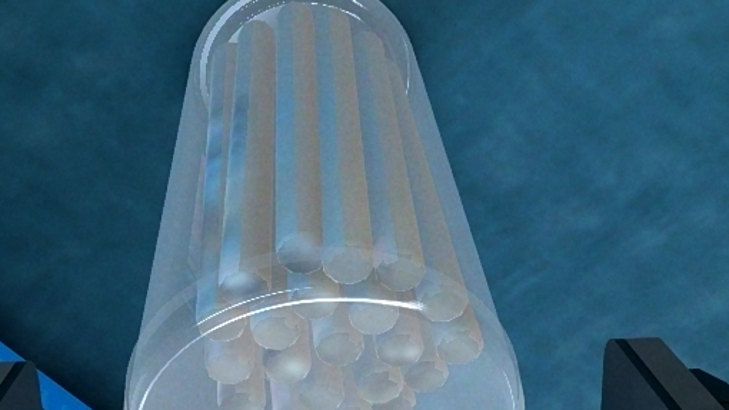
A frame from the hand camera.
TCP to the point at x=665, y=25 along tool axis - 8.5 cm.
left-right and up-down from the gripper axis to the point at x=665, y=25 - Right: 7.7 cm; up: 4.9 cm.
